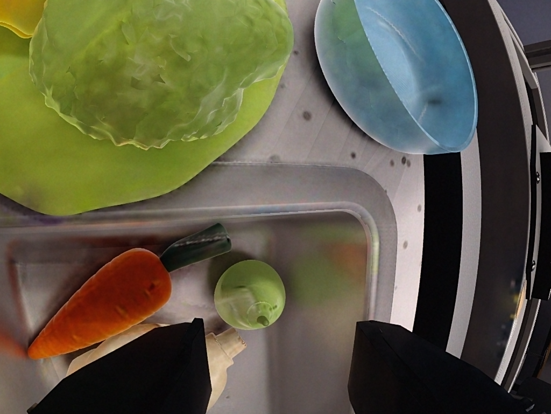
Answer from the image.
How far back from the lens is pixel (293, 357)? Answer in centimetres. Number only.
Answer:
13.0
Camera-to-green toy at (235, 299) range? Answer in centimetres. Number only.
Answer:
10.3
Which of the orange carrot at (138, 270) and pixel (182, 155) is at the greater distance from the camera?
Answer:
orange carrot at (138, 270)
